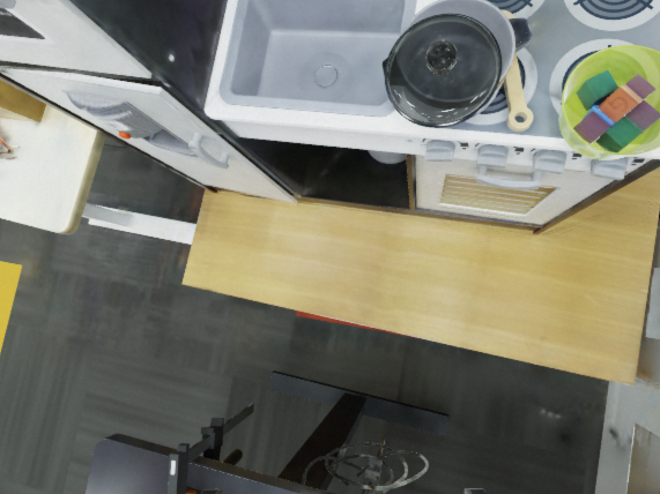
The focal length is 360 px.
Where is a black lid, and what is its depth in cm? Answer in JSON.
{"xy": [435, 89], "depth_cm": 37.5}
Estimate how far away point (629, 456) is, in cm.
97.9
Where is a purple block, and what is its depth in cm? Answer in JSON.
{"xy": [640, 113], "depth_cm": 38.2}
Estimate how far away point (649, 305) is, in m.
1.00
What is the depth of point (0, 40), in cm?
41.8
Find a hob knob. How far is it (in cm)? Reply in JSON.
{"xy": [542, 163], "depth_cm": 47.2}
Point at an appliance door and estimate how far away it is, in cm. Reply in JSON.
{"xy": [171, 122], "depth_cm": 54.1}
